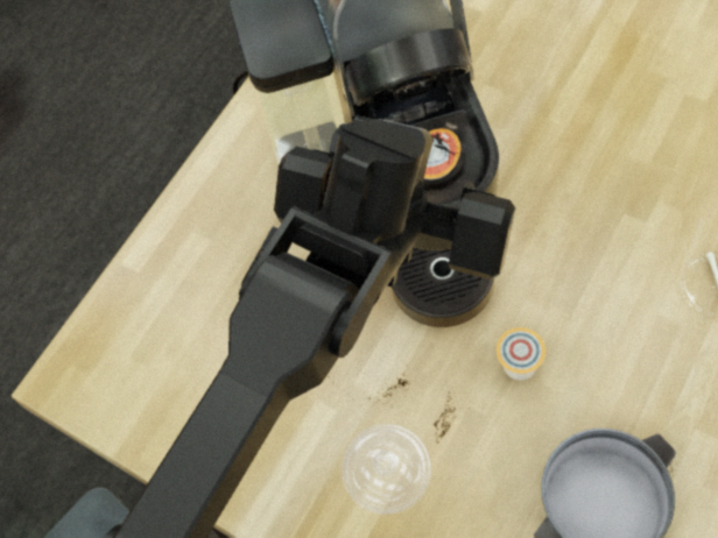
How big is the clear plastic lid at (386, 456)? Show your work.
True size: about 9.2 cm
Edge pixels: (386, 423), (386, 514)
Size in the image = 514 - 423 = 91 px
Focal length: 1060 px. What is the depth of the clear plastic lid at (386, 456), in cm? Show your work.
Distance from the camera = focal length * true size / size in the image = 1060 * 9.2 / 91 = 107.2 cm
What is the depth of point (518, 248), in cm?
121.6
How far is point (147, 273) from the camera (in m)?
1.255
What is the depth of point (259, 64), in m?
1.012
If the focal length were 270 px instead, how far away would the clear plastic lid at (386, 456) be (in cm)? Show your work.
Distance from the camera = focal length * true size / size in the image = 270 * 9.2 / 91 = 27.3 cm
